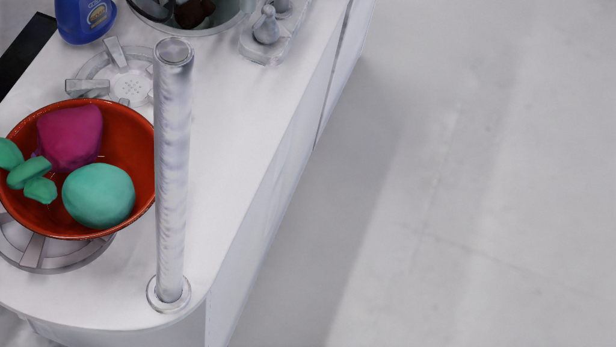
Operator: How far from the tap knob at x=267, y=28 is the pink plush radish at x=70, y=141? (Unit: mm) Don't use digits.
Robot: two hundred eighty-three millimetres
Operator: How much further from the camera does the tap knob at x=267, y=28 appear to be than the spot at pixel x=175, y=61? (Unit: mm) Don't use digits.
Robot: four hundred thirty-nine millimetres
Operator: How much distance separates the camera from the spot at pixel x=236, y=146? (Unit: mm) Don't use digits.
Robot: eight hundred forty-five millimetres
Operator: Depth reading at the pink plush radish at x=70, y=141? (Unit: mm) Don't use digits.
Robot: seven hundred fourteen millimetres
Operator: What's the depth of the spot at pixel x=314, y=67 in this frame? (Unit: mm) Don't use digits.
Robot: nine hundred twenty millimetres
